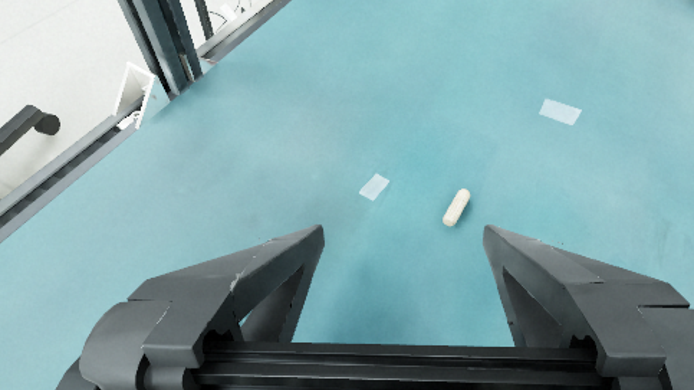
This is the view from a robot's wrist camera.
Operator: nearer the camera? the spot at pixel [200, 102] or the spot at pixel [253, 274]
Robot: the spot at pixel [253, 274]
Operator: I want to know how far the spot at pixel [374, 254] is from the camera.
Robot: approximately 20.2 centimeters
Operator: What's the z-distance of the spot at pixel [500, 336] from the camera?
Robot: approximately 18.2 centimeters
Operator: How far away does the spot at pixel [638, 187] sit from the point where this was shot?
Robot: approximately 23.6 centimeters
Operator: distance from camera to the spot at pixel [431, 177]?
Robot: approximately 23.0 centimeters
